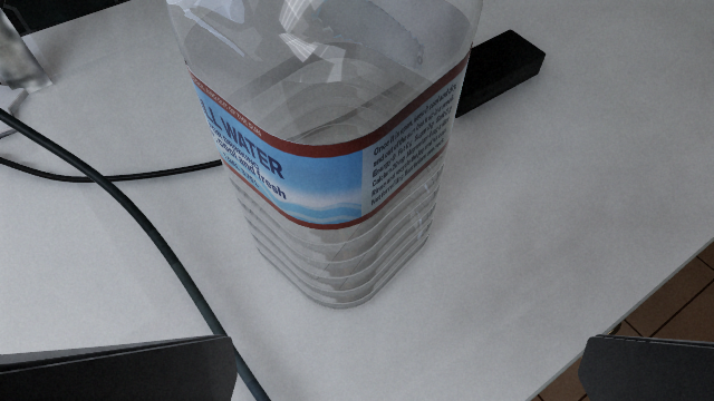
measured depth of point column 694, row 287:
141.6 centimeters
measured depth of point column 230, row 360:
9.7 centimeters
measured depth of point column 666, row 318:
136.2 centimeters
